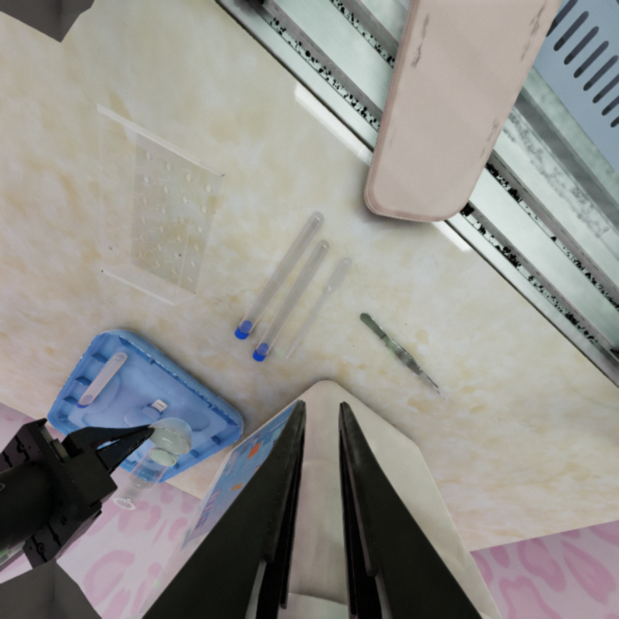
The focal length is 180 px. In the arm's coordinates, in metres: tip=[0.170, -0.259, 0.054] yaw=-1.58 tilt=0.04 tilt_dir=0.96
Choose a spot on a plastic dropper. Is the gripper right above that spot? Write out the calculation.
Plastic dropper: pixel (334, 284)
Going straight down, the gripper lands at: (328, 313)
Error right in the image ~ 0.006 m
Error up in the image ~ 0.038 m
Image right, in the arm's axes = (cos(yaw), sin(yaw)) = (cos(-1.58), sin(-1.58)) = (-0.009, -1.000)
Image up, in the arm's axes = (-sin(yaw), cos(yaw)) = (1.000, -0.009)
Move = error right * image right + error up * image up = 0.006 * (-0.009, -1.000) + 0.038 * (1.000, -0.009) = (0.038, -0.006) m
Goal = tip + move = (0.170, -0.259) + (0.038, -0.006) = (0.208, -0.265) m
Length of the move = sqrt(0.038**2 + (-0.006)**2) = 0.038 m
Lined up (within 0.02 m)? 0.038 >= 0.02, so no
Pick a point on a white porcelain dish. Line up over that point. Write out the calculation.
White porcelain dish: pixel (172, 429)
Going straight down, the gripper lands at: (328, 313)
Error right in the image ~ -0.193 m
Error up in the image ~ -0.147 m
Image right, in the arm's axes = (cos(yaw), sin(yaw)) = (cos(-1.58), sin(-1.58)) = (-0.009, -1.000)
Image up, in the arm's axes = (-sin(yaw), cos(yaw)) = (1.000, -0.009)
Move = error right * image right + error up * image up = -0.193 * (-0.009, -1.000) + (-0.147) * (1.000, -0.009) = (-0.145, 0.194) m
Goal = tip + move = (0.170, -0.259) + (-0.145, 0.194) = (0.025, -0.065) m
Length of the move = sqrt((-0.145)**2 + 0.194**2) = 0.242 m
Lined up to begin with (within 0.02 m)? 0.242 >= 0.02, so no
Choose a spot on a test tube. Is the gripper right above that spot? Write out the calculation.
Test tube: pixel (301, 288)
Going straight down, the gripper lands at: (328, 313)
Error right in the image ~ -0.027 m
Error up in the image ~ 0.033 m
Image right, in the arm's axes = (cos(yaw), sin(yaw)) = (cos(-1.58), sin(-1.58)) = (-0.009, -1.000)
Image up, in the arm's axes = (-sin(yaw), cos(yaw)) = (1.000, -0.009)
Move = error right * image right + error up * image up = -0.027 * (-0.009, -1.000) + 0.033 * (1.000, -0.009) = (0.033, 0.027) m
Goal = tip + move = (0.170, -0.259) + (0.033, 0.027) = (0.203, -0.232) m
Length of the move = sqrt(0.033**2 + 0.027**2) = 0.043 m
Lined up (within 0.02 m)? 0.043 >= 0.02, so no
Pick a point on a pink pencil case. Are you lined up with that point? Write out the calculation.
Pink pencil case: pixel (459, 89)
Going straight down, the gripper lands at: (328, 313)
Error right in the image ~ 0.071 m
Error up in the image ~ 0.159 m
Image right, in the arm's axes = (cos(yaw), sin(yaw)) = (cos(-1.58), sin(-1.58)) = (-0.009, -1.000)
Image up, in the arm's axes = (-sin(yaw), cos(yaw)) = (1.000, -0.009)
Move = error right * image right + error up * image up = 0.071 * (-0.009, -1.000) + 0.159 * (1.000, -0.009) = (0.158, -0.072) m
Goal = tip + move = (0.170, -0.259) + (0.158, -0.072) = (0.328, -0.331) m
Length of the move = sqrt(0.158**2 + (-0.072)**2) = 0.174 m
Lined up (within 0.02 m)? 0.174 >= 0.02, so no
